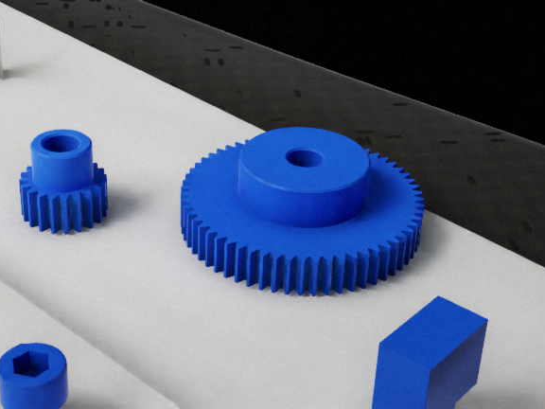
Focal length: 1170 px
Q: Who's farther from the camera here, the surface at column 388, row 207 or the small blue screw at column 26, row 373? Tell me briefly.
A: It's the surface at column 388, row 207.
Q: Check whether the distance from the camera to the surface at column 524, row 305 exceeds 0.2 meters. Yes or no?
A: yes
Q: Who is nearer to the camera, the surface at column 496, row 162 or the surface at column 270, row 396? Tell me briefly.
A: It's the surface at column 270, row 396.
